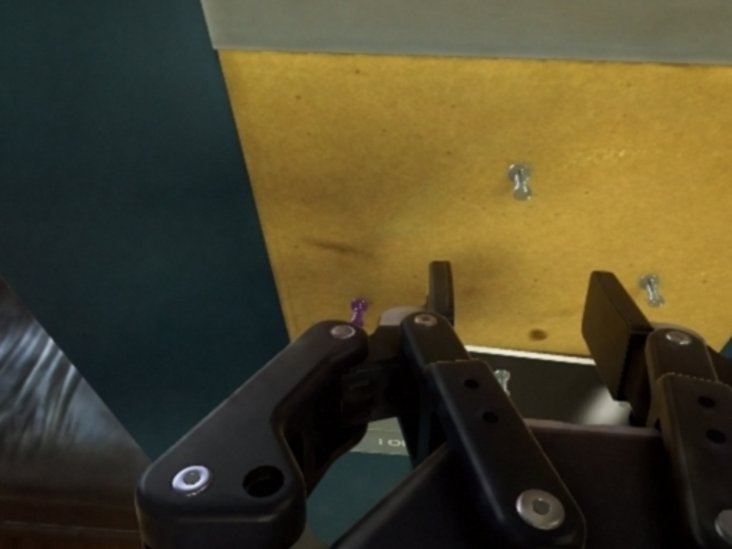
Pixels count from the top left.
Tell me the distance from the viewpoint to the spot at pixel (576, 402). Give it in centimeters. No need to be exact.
roughly 32 centimeters
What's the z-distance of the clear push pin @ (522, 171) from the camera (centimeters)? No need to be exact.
roughly 20 centimeters
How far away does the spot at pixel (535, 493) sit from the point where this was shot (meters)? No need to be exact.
roughly 0.07 meters
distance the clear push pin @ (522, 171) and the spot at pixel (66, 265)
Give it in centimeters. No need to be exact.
roughly 24 centimeters
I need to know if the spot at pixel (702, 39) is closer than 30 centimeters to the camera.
yep
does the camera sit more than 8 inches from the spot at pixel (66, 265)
yep
